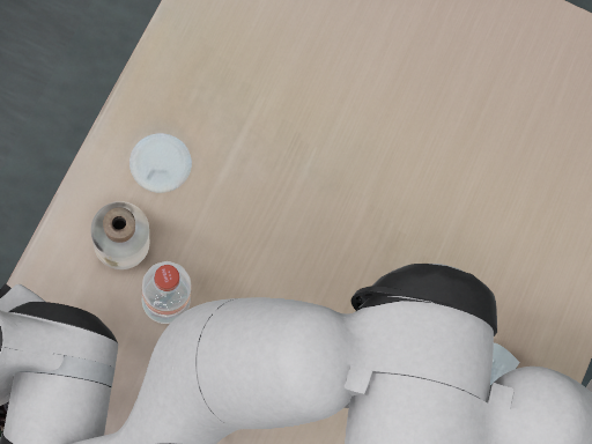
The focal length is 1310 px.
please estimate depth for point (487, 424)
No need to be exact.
3 ft

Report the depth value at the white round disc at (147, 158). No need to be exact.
5 ft

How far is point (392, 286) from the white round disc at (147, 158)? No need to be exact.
2 ft

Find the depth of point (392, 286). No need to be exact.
3 ft

